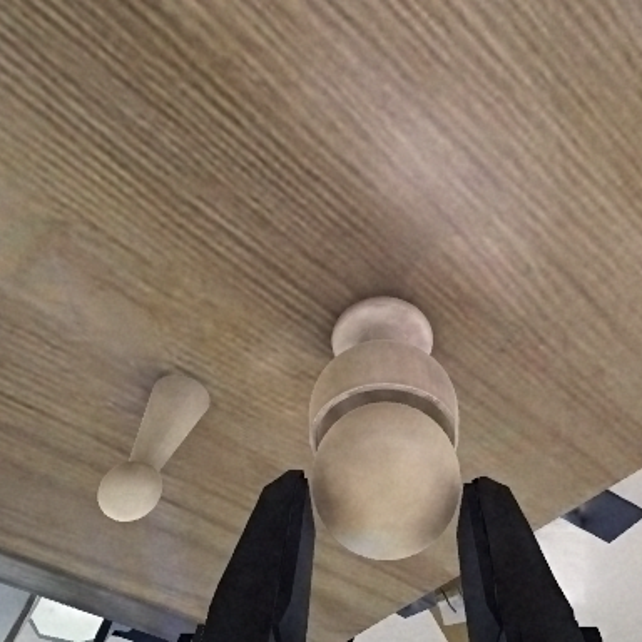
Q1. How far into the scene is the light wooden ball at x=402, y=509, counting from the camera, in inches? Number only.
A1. 4.2

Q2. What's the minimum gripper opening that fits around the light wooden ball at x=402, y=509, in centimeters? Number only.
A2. 3.8

